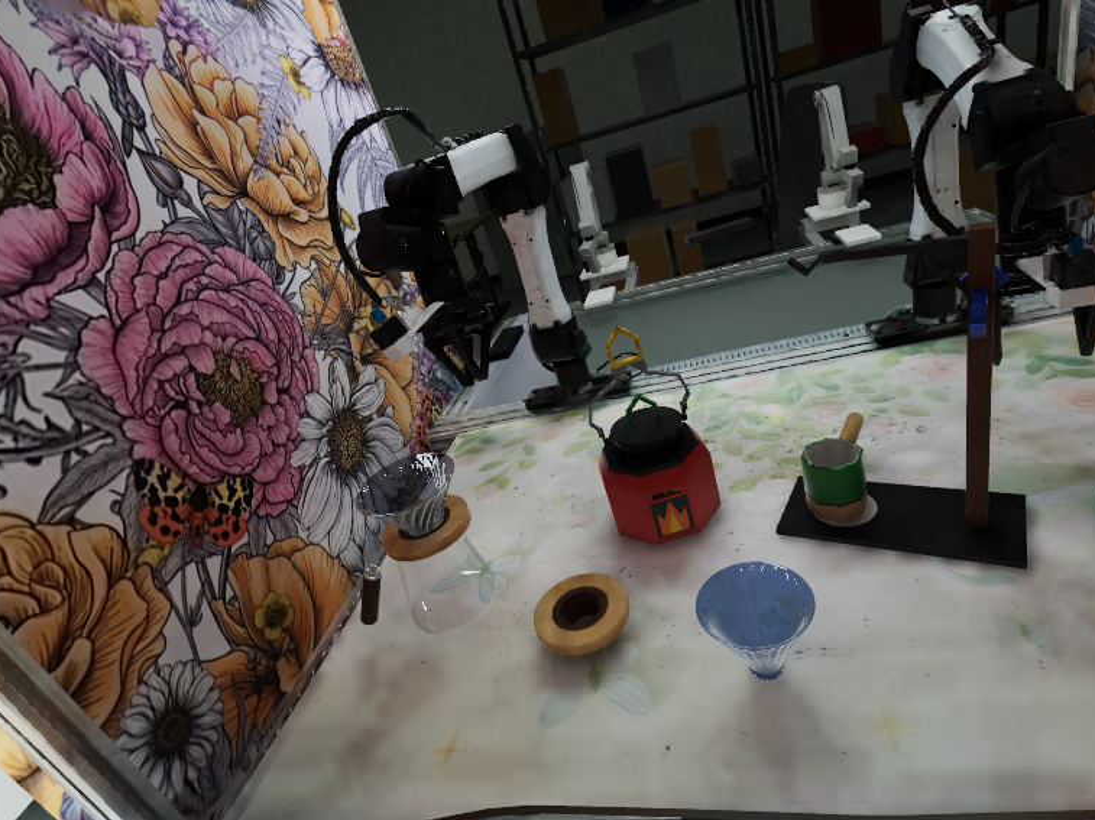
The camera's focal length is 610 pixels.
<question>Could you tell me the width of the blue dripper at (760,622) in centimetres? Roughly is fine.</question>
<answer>9 cm</answer>
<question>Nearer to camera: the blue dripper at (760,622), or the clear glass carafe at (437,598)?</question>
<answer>The blue dripper</answer>
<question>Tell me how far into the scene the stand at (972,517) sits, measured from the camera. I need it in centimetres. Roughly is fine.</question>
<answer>60 cm</answer>
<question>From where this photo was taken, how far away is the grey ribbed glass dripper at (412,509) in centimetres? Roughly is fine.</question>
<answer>61 cm</answer>
